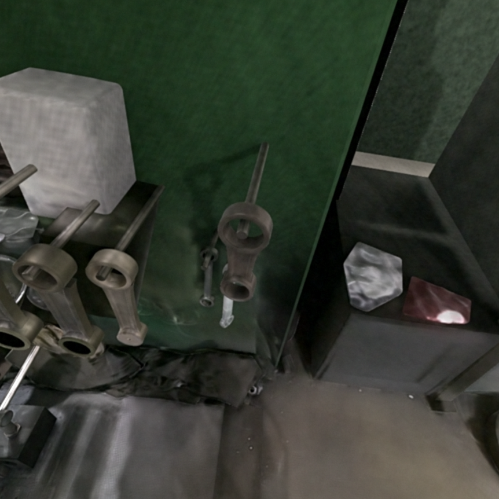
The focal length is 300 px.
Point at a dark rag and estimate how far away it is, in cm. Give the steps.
Position in the image: (165, 375)
Opposite edges: (142, 396), (146, 348)
Size in pixels = √((146 - 142)² + (396 - 348)²) = 48 px
Real size ≈ 8.5 cm
Depth = focal length · real size / size in pixels = 300 · 8.5 / 48 = 53.1 cm
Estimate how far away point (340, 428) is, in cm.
55.2
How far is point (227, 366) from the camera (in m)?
0.576
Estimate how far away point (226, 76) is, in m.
0.269
